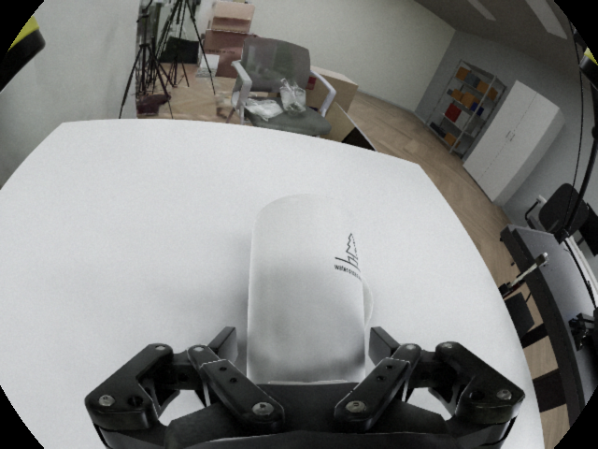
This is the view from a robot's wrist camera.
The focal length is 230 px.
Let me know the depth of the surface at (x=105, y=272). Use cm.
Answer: 15 cm
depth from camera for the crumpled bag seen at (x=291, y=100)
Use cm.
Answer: 117 cm
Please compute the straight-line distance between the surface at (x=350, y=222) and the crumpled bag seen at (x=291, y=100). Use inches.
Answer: 48 in
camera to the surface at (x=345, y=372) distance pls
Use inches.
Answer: 4 in
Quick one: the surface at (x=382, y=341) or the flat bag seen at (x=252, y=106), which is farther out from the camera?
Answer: The flat bag seen at (x=252, y=106)
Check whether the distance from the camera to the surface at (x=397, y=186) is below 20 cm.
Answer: No
